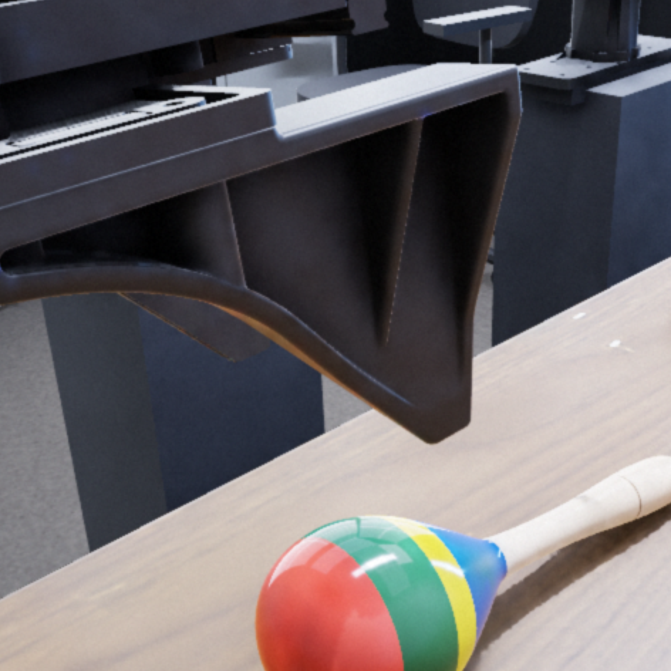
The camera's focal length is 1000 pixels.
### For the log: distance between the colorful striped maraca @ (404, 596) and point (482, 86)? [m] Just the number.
0.139

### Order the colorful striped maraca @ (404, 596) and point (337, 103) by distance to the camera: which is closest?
point (337, 103)

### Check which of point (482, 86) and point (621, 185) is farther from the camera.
point (621, 185)

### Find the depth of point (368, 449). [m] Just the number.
0.402

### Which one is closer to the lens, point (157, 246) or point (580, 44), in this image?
point (157, 246)

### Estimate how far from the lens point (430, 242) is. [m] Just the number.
0.194

